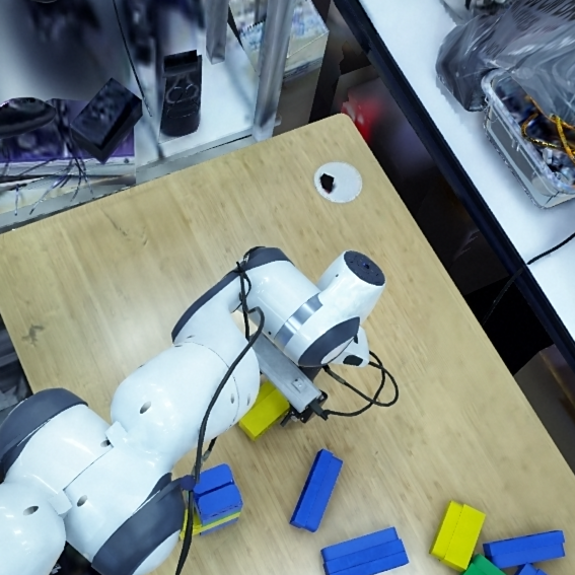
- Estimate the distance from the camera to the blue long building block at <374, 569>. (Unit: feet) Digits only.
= 4.3
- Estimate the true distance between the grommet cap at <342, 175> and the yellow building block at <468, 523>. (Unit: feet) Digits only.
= 2.2
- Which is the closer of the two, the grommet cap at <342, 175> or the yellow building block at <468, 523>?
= yellow building block
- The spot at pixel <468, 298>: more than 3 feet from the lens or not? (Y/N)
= Y
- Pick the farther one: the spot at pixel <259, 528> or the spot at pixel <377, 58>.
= spot at pixel <377, 58>
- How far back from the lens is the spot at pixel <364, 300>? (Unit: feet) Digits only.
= 3.8
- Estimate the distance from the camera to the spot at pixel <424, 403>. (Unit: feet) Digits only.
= 4.8
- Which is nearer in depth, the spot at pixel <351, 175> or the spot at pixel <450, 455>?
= spot at pixel <450, 455>
